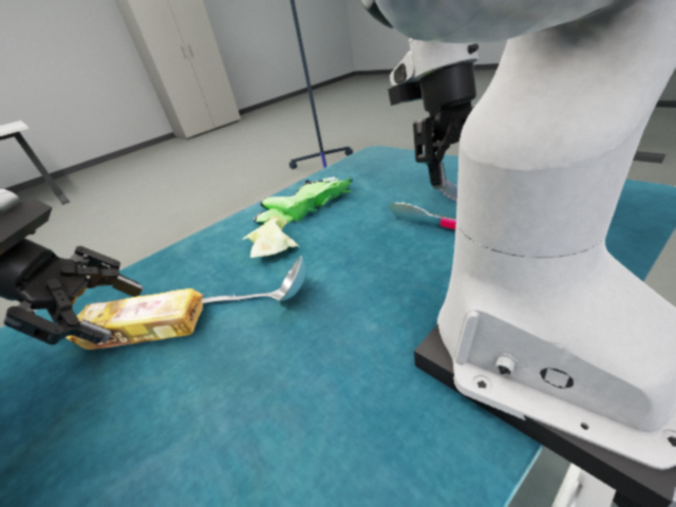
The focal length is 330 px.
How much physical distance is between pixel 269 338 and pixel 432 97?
404 millimetres

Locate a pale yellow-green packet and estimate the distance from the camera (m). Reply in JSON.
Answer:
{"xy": [266, 239], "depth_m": 0.579}

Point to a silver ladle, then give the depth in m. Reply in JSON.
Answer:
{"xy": [287, 293], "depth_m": 0.457}

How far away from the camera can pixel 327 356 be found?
15.69 inches

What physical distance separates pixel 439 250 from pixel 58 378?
1.862ft

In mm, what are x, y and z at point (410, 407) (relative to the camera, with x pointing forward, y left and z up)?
(332, -72, -154)

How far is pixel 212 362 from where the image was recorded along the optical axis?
0.42 m

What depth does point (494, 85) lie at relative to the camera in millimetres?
250

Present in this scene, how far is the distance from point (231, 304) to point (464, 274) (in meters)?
0.35

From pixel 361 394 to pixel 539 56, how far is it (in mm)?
329

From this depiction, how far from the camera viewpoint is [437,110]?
1.557 ft

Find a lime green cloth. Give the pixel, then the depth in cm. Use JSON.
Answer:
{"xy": [313, 196], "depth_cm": 68.7}

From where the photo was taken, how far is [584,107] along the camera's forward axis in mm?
195

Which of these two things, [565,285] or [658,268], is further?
[658,268]

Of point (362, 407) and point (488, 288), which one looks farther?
point (362, 407)

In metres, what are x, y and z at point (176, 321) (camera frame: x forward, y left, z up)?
(0.448, 0.217, -0.092)

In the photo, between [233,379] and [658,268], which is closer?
[233,379]

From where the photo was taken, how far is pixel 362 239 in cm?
59.2

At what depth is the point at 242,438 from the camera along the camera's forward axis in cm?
33.4

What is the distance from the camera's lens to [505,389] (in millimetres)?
298
